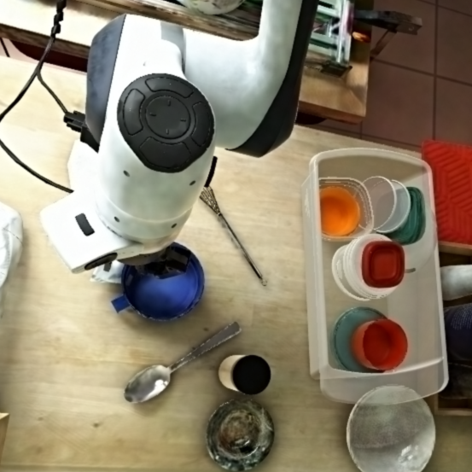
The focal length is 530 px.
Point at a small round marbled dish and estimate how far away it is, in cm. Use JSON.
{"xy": [253, 428], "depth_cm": 75.5}
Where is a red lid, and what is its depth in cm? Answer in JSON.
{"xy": [375, 264], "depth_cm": 75.4}
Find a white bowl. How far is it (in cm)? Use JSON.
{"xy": [384, 439], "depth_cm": 81.5}
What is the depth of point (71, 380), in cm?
69.3
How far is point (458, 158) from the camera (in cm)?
93.8
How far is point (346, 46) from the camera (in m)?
0.901
